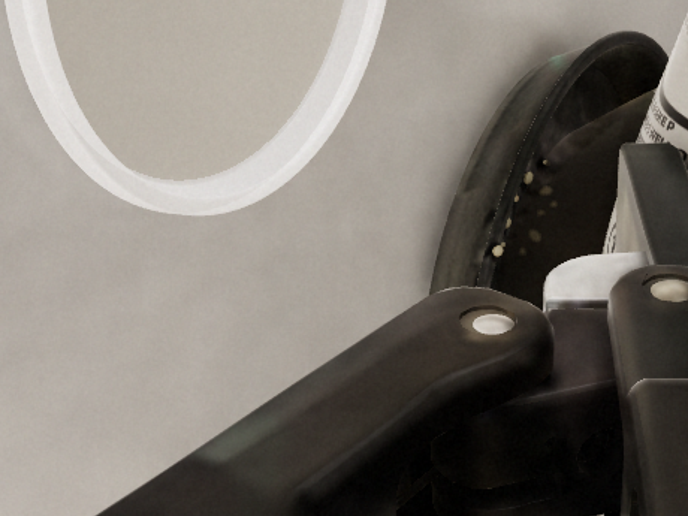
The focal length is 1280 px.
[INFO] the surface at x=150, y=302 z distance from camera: 10.9 in
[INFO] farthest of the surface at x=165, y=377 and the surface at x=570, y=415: the surface at x=165, y=377
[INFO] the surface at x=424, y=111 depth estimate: 14.0 in
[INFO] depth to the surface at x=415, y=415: 4.2 in
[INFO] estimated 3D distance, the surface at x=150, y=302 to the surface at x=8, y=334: 1.5 in
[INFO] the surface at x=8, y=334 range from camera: 9.6 in
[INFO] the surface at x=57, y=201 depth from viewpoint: 9.7 in
